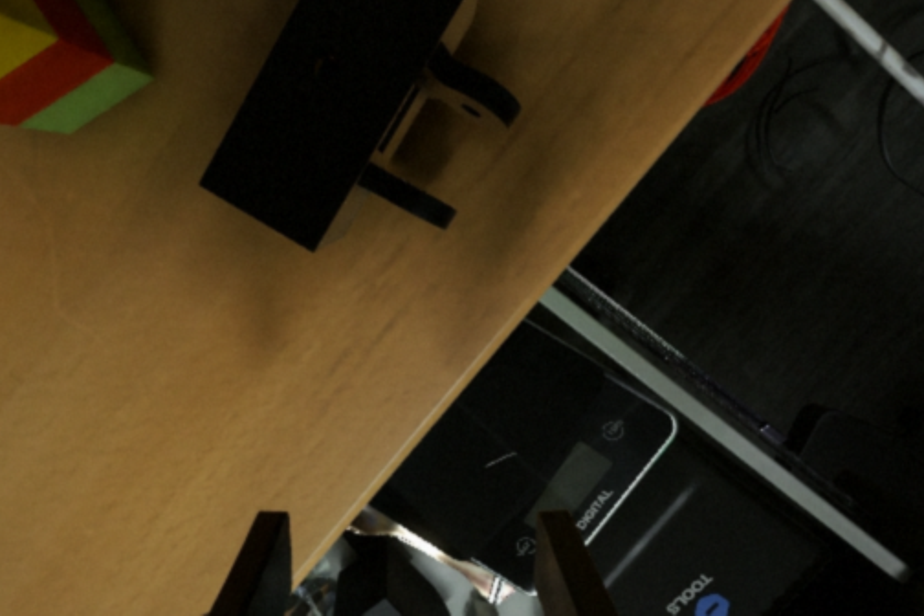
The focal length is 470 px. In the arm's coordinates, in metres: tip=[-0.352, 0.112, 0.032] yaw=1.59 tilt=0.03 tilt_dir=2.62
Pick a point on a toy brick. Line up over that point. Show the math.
Toy brick: at (74, 30)
Spot straight below the gripper: (413, 437)
Gap right in the image ≈ -0.079 m
Gap up in the image ≈ 0.120 m
Image right, in the arm's axes = (cos(yaw), sin(yaw)) = (cos(1.59), sin(1.59)) = (-0.019, 1.000)
Image up, in the arm's axes = (-sin(yaw), cos(yaw)) = (-1.000, -0.019)
Move = gap right × image right + gap up × image up = -0.079 × (-0.019, 1.000) + 0.120 × (-1.000, -0.019) = (-0.118, -0.081) m
New position = tip + move = (-0.352, 0.112) + (-0.118, -0.081) = (-0.470, 0.031) m
Distance to move = √((-0.118)² + (-0.081)²) = 0.143 m
Lined up before moving (within 0.02 m)? 0.143 ≥ 0.02, so no
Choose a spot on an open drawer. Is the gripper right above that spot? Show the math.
Open drawer: at (910, 556)
Spot straight below the gripper: (413, 437)
Gap right in the image ≈ 0.295 m
Gap up in the image ≈ -0.133 m
Image right, in the arm's axes = (cos(yaw), sin(yaw)) = (cos(1.59), sin(1.59)) = (-0.019, 1.000)
Image up, in the arm's axes = (-sin(yaw), cos(yaw)) = (-1.000, -0.019)
Move = gap right × image right + gap up × image up = 0.295 × (-0.019, 1.000) + (-0.133) × (-1.000, -0.019) = (0.127, 0.298) m
New position = tip + move = (-0.352, 0.112) + (0.127, 0.298) = (-0.225, 0.410) m
Distance to move = √(0.127² + 0.298²) = 0.324 m
Lined up (within 0.02 m)? 0.324 ≥ 0.02, so no
